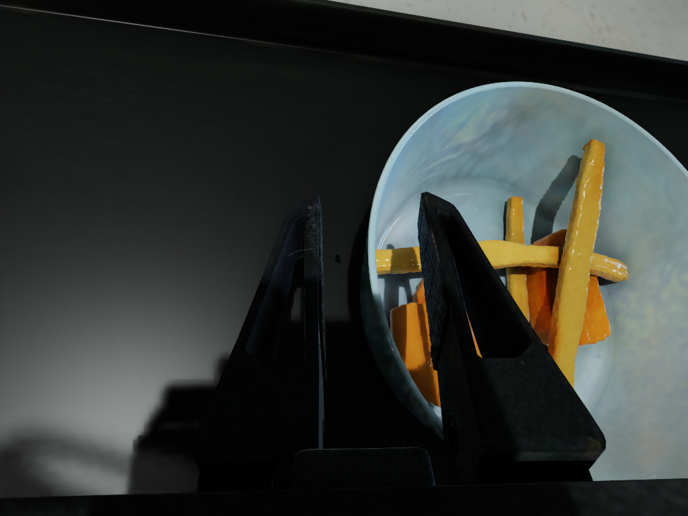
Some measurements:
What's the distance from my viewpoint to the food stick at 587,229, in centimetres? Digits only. 15.5
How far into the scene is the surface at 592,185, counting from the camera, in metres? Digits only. 0.155
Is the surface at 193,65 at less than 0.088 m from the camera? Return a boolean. False
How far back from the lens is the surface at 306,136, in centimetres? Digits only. 18.0
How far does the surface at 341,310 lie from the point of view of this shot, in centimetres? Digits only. 16.3
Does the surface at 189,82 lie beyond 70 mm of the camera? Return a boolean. True
